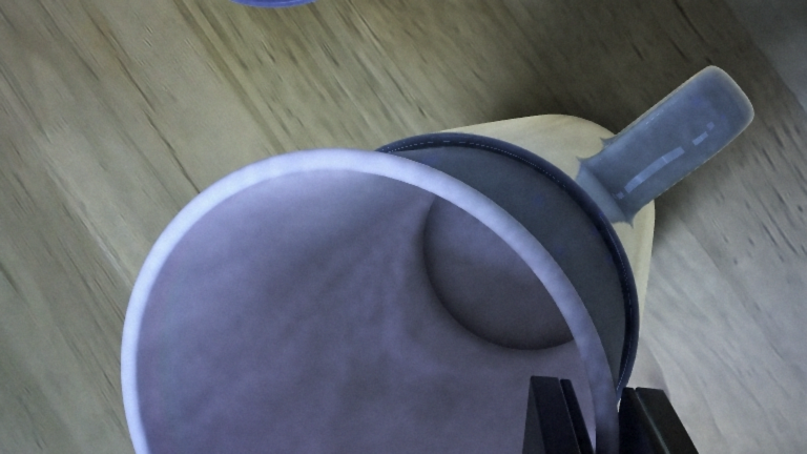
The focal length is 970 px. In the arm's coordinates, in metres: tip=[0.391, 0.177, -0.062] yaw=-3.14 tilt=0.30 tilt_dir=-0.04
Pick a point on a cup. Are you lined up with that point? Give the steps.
Cup: at (641, 170)
Spot straight below the gripper: (603, 400)
Gap right in the picture ≈ -0.004 m
Gap up in the picture ≈ 0.035 m
Picture right, in the arm's axes = (cos(yaw), sin(yaw)) = (cos(-3.14), sin(-3.14)) = (-1.000, -0.002)
Picture up, in the arm's axes = (-sin(yaw), cos(yaw)) = (0.002, -1.000)
Move = gap right * picture right + gap up * picture up = -0.004 * (-1.000, -0.002) + 0.035 * (0.002, -1.000) = (0.004, -0.035) m
Goal = tip + move = (0.391, 0.177) + (0.004, -0.035) = (0.395, 0.142) m
Distance to move = sqrt(0.004^2 + (-0.035)^2) = 0.035 m
Lined up (within 0.02 m)? 0.035 >= 0.02, so no
